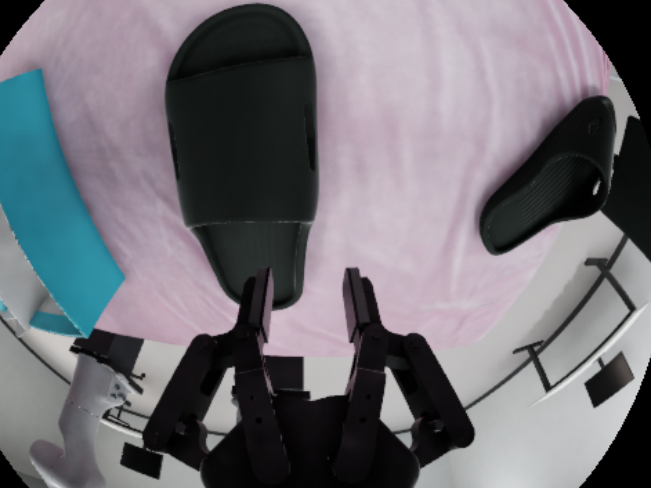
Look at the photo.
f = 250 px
the shoe box at column 35, row 196 lateral position vs fingertips:
Left: 249 millimeters.
lateral correction for the dark slipper at column 231, row 86:
Left.
measured fingertip distance to the surface at column 93, row 288:
250 millimeters.
gripper tip distance to the surface at column 419, row 138:
144 millimeters.
tool tip to the dark slipper at column 231, row 86 along axis:
56 millimeters.
